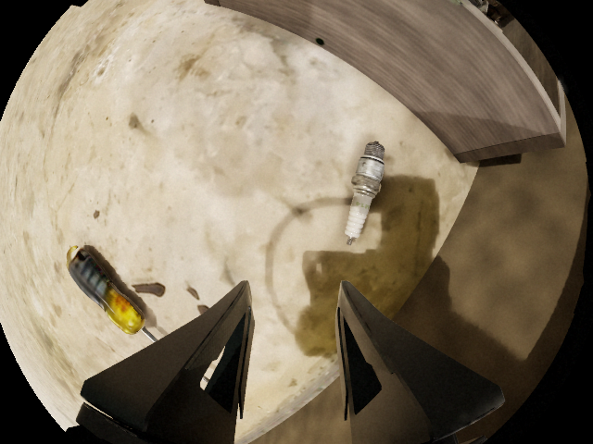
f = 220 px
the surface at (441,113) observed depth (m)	0.125
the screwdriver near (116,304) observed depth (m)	0.136
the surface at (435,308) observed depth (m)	0.138
